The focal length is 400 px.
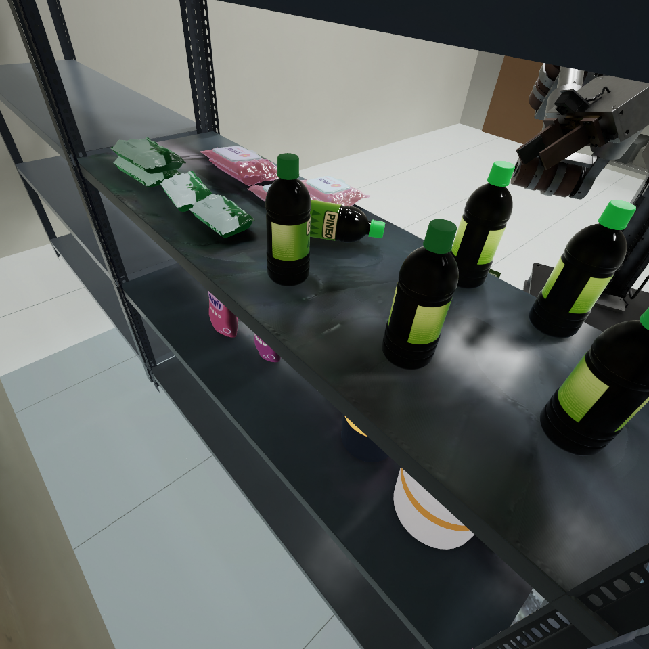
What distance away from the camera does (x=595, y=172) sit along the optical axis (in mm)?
772

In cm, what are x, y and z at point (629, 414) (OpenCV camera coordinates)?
(29.2, 8.6, 38.6)

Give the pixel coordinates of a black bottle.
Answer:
(478, 260)

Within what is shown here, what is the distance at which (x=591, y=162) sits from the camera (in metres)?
0.77

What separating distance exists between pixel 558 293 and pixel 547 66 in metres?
0.75

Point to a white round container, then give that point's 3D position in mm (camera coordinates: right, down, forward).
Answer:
[415,516], at (154, 326, 680)

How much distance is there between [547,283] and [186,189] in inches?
26.19

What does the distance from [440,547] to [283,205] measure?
63.8cm

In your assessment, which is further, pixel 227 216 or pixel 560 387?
pixel 227 216

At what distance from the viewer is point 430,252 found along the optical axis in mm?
424

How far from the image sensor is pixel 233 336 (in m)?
1.07

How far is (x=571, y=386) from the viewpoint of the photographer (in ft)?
1.35

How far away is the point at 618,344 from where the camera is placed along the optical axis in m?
0.36

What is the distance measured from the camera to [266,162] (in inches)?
34.75

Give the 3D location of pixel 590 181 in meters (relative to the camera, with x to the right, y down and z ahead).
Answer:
(0.517, -0.278, 0.787)

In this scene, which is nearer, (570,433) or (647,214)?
(570,433)

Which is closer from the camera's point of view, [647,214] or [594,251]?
[594,251]

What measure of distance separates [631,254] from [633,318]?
23.1 centimetres

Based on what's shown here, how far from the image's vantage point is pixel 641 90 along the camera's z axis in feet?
1.64

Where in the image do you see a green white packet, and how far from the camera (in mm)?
(239,221), 729 mm
